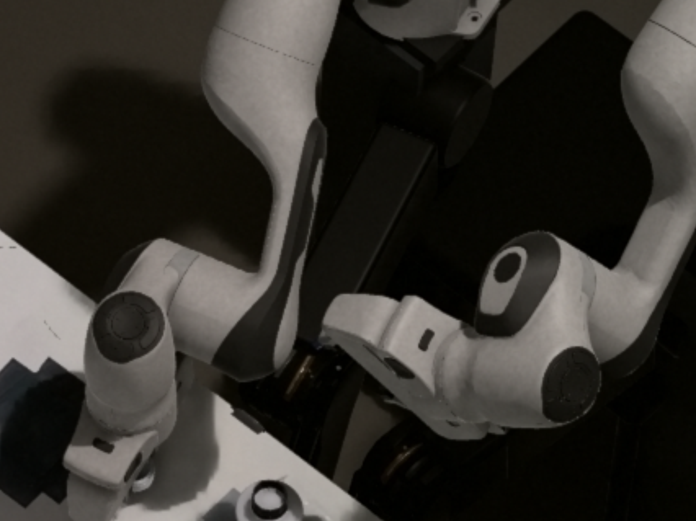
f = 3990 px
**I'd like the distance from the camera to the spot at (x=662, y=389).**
4.54 metres

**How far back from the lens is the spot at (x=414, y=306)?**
3.66 metres

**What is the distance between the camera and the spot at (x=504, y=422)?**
3.62 metres

